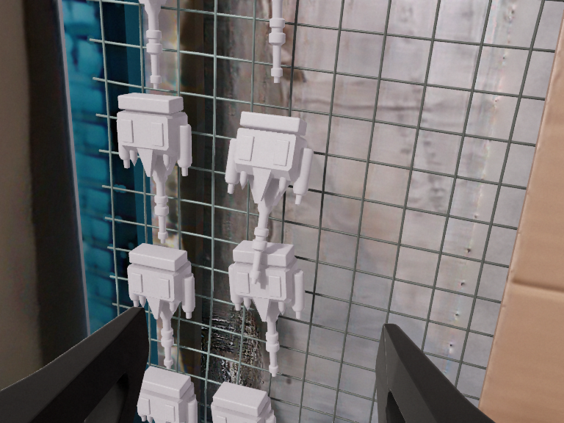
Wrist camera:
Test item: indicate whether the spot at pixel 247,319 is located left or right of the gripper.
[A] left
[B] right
A
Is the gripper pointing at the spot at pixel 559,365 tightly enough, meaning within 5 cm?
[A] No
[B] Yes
A
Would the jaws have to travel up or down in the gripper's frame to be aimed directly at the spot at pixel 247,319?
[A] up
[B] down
B
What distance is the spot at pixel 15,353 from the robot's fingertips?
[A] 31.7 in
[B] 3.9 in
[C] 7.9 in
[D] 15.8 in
C
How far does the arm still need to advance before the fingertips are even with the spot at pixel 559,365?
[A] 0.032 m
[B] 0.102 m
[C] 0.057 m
C
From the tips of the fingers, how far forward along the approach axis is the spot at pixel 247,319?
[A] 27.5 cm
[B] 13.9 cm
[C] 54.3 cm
B
